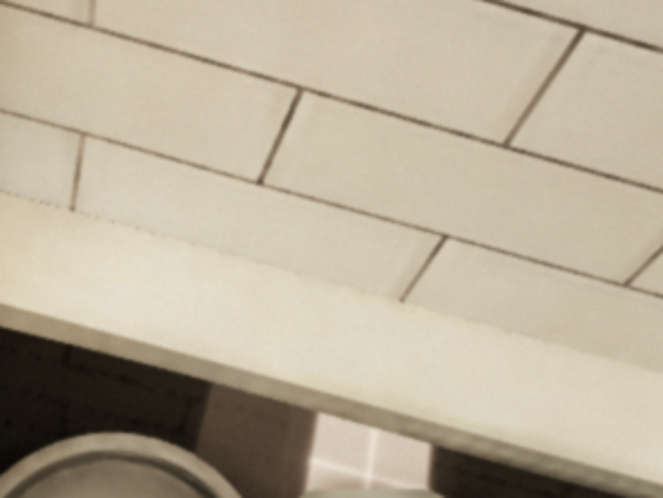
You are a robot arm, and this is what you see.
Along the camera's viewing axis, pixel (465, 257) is 0.256 m out.
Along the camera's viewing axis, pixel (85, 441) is 0.196 m out.
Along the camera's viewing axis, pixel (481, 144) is 0.220 m out.
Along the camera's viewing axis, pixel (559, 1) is 0.185 m out.
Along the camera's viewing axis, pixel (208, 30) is 0.202 m out.
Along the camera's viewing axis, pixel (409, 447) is 0.248 m out.
